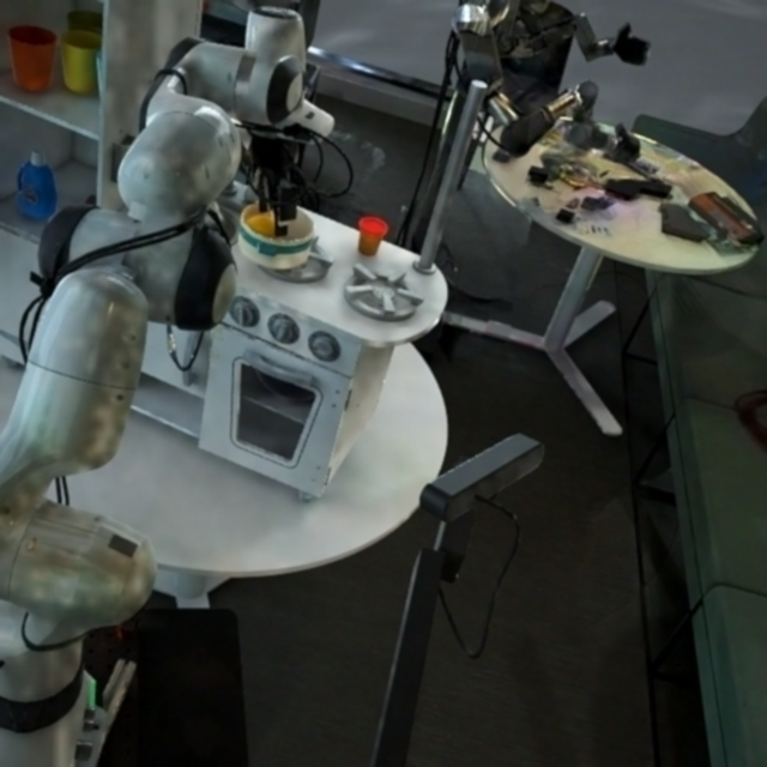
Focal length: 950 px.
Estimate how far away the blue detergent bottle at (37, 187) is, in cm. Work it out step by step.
True size: about 9.8 cm
Edges: (37, 166), (37, 219)
Size in pixels = 219 - 166 = 53 px
Depth = focal length * true size / size in pixels = 950 * 9.8 / 53 = 175.7 cm
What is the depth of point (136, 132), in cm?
159.6
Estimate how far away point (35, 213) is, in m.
1.71
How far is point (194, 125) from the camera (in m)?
1.06
